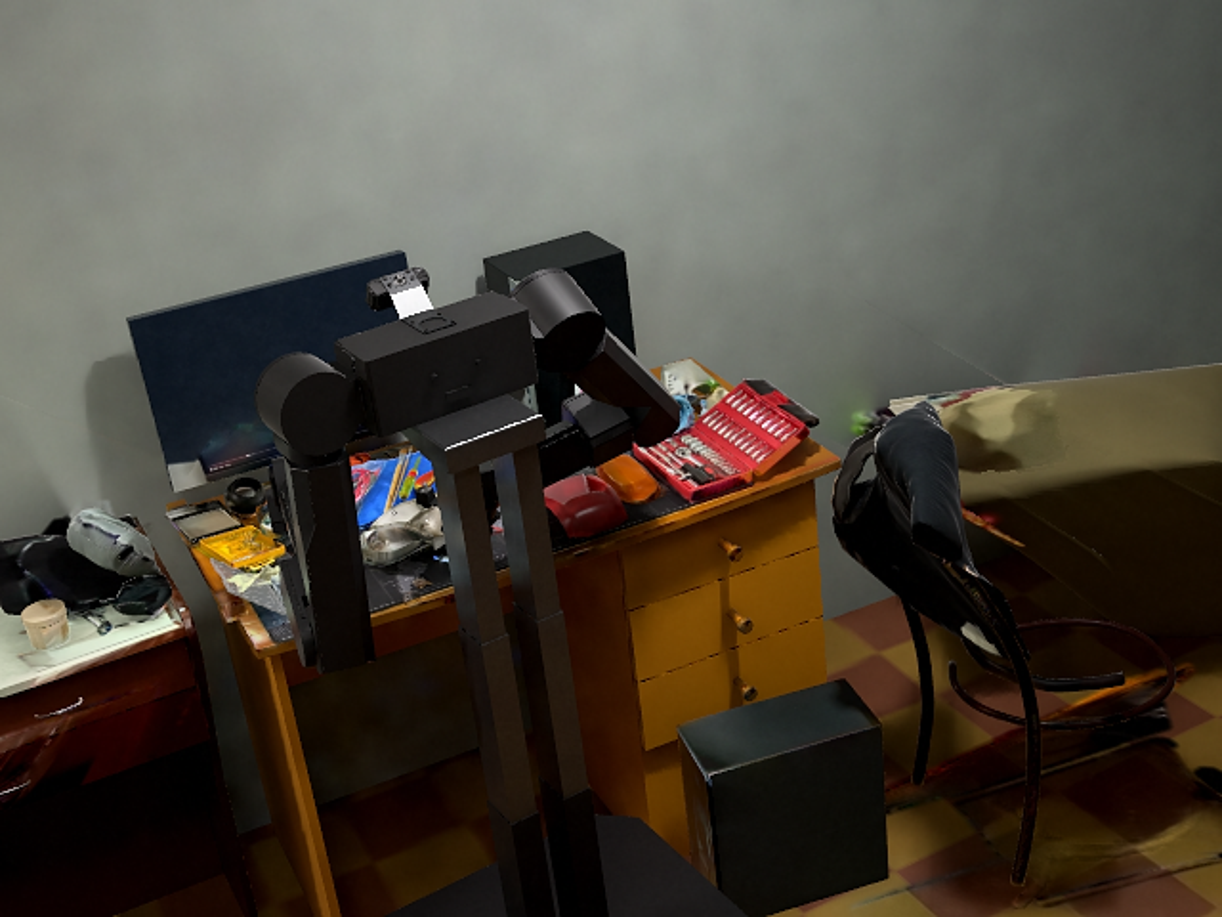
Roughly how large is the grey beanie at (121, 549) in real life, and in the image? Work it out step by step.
Physical size ≈ 17.0 cm
Edge pixels: (72, 521), (160, 571)
Size in the image = sqrt((160 - 72)^2 + (571 - 521)^2) = 101 px
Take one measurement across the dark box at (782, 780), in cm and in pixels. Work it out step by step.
Physical size ≈ 40.1 cm
Edge pixels: (761, 701), (816, 901)
Size in the image = sqrt((816 - 761)^2 + (901 - 701)^2) = 207 px
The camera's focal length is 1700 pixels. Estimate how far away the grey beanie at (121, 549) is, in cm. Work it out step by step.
Distance from the camera = focal length * physical size / size in the image = 1700 * 17.0 / 101 = 286.1 cm
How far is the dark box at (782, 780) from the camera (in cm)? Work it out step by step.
Distance from the camera = focal length * physical size / size in the image = 1700 * 40.1 / 207 = 329.3 cm
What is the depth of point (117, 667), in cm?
280.8
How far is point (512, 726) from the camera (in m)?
2.550
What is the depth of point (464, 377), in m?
2.409
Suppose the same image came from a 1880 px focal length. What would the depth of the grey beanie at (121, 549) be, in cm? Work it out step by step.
Distance from the camera = focal length * physical size / size in the image = 1880 * 17.0 / 101 = 316.4 cm
